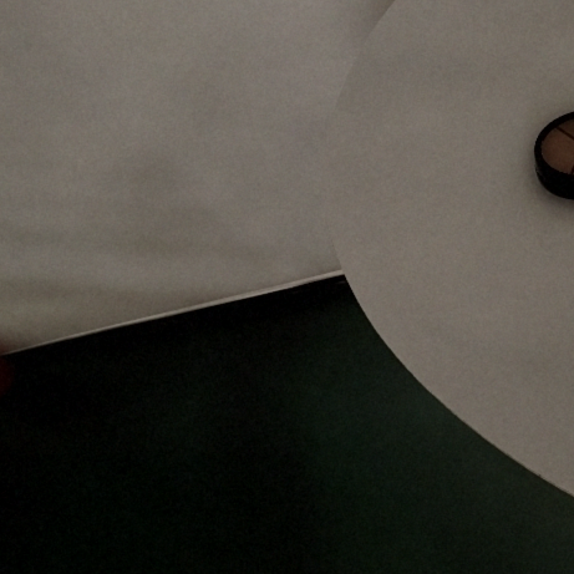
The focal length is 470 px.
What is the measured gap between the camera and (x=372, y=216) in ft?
1.027

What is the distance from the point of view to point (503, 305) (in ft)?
0.810

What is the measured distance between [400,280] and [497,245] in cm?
5.9

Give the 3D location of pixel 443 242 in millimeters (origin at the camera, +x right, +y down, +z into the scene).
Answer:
(96, -27, 280)

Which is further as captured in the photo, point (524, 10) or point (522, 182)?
point (524, 10)

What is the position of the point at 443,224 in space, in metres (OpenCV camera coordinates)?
(0.098, -0.039, 0.285)

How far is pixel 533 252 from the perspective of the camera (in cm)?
25.2

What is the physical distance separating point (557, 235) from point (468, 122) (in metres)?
0.107

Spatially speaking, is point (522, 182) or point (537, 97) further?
point (537, 97)

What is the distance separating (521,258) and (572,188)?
0.045 m

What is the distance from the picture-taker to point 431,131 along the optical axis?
0.323m

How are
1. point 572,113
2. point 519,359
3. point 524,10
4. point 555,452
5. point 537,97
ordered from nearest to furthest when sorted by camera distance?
1. point 555,452
2. point 519,359
3. point 572,113
4. point 537,97
5. point 524,10

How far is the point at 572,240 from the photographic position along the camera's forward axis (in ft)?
0.803

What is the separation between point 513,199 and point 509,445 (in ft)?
0.459

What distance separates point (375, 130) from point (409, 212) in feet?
0.277

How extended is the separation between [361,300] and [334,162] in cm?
12.1

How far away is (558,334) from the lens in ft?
0.749

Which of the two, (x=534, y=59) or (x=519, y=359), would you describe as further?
(x=534, y=59)

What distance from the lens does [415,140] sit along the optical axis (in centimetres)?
32.6

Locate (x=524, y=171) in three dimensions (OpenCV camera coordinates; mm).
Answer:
(145, -70, 276)

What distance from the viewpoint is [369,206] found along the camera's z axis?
318mm

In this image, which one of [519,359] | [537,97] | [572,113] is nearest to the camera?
[519,359]

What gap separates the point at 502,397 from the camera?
0.748 feet
